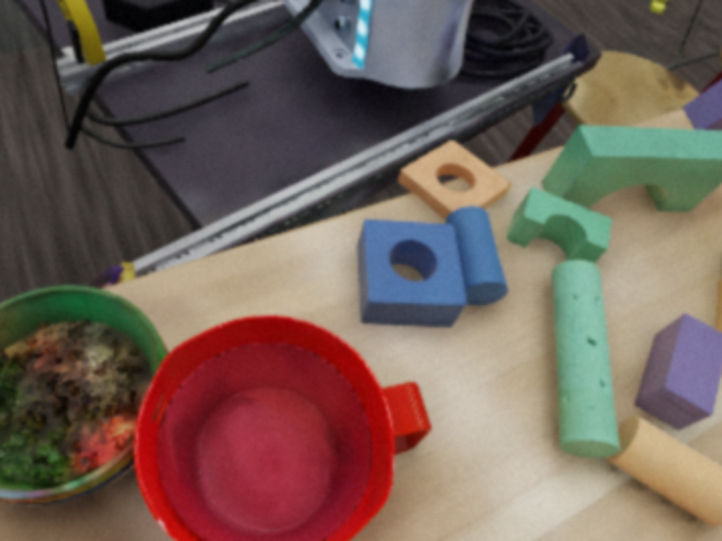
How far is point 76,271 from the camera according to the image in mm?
1557

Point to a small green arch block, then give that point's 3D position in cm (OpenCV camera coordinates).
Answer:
(542,208), at (15.5, -5.3, 48.1)

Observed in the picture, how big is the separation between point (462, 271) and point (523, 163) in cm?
18.0

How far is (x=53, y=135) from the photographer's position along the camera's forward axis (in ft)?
5.936

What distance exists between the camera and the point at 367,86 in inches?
26.12

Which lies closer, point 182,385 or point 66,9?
point 182,385

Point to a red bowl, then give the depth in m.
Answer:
[269, 491], 0.348 m

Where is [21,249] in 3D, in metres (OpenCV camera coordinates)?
(-0.991, -0.062, 1.568)

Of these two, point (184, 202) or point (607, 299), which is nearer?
point (607, 299)

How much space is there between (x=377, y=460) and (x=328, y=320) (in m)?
0.134

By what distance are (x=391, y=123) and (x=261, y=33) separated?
206mm

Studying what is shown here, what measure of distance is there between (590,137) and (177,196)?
1.256 ft

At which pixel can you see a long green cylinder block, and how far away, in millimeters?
(578, 293), 440 millimeters

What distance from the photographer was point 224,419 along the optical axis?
0.366m

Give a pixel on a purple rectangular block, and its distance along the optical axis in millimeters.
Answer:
(690, 377), 414 millimeters

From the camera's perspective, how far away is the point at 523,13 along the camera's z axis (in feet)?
2.400

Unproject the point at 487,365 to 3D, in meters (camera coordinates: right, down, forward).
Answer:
(0.097, 0.073, 0.432)

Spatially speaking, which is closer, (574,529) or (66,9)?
(574,529)

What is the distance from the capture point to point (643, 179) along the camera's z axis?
20.00 inches

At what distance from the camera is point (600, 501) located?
391 mm

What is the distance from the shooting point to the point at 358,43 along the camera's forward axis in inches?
21.52
